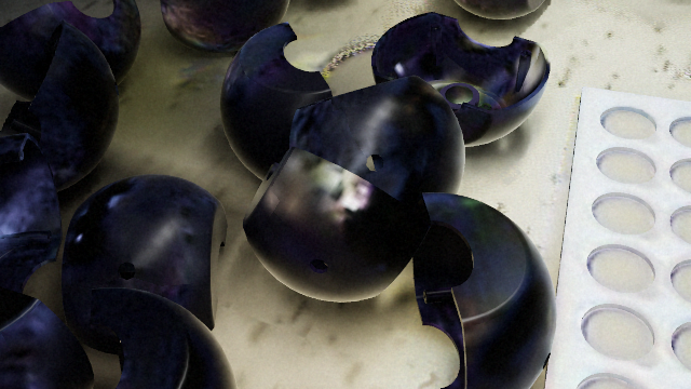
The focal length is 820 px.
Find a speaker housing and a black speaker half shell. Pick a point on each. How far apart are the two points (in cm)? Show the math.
Speaker housing: at (70, 128), depth ≈ 35.0 cm
Black speaker half shell: at (307, 228), depth ≈ 28.4 cm
Gap across the image ≈ 11.1 cm
Depth gap = 35.0 - 28.4 = 6.6 cm
Distance = sqrt(gap across the image^2 + depth gap^2) = sqrt(11.1^2 + 6.6^2) = 12.9 cm
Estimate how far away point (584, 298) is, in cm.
32.7
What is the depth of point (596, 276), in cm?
33.9
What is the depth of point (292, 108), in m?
0.35
